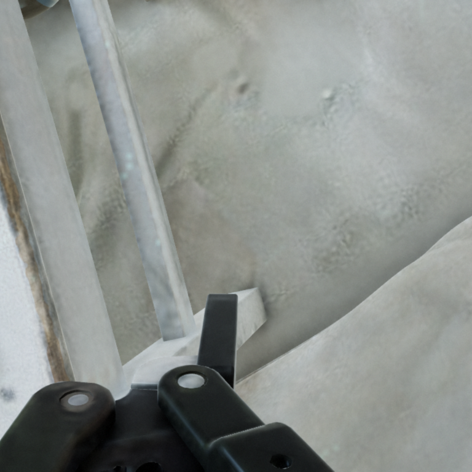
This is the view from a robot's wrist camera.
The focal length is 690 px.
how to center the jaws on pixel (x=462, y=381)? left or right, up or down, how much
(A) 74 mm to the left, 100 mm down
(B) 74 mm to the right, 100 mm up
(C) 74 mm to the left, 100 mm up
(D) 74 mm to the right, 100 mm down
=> (D) 74 mm to the right, 100 mm down
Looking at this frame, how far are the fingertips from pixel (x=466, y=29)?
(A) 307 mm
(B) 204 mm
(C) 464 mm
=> (A) 307 mm
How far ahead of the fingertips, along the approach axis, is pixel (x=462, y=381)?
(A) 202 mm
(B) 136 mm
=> (B) 136 mm
